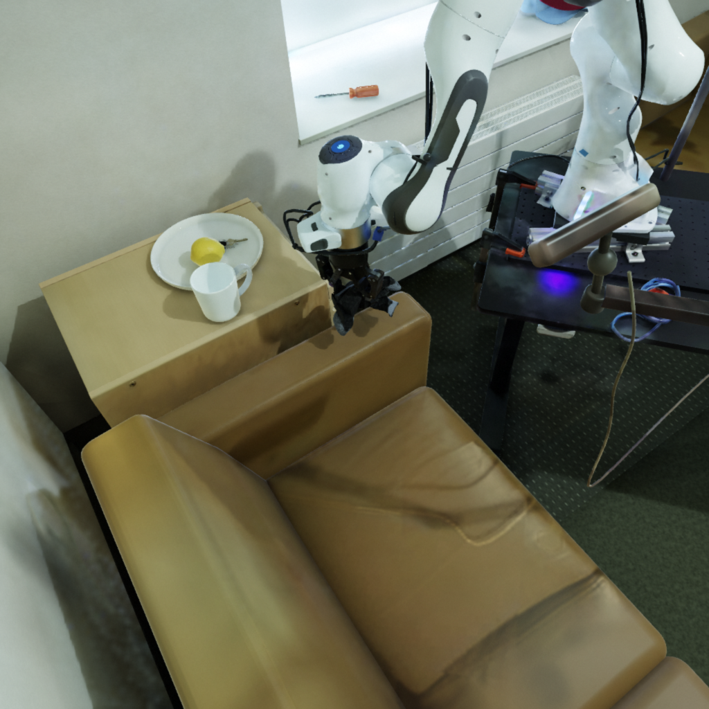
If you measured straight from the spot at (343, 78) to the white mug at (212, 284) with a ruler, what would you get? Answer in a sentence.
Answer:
The 3D distance between the spot at (343, 78) and the white mug at (212, 284) comes to 3.1 ft.
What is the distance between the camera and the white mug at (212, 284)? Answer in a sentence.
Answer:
From the look of it, the white mug at (212, 284) is 4.1 ft from the camera.
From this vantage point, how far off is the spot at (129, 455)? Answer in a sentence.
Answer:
In camera coordinates, the spot at (129, 455) has a depth of 2.9 ft.
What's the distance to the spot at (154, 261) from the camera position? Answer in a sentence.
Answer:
The spot at (154, 261) appears at a camera distance of 4.4 ft.
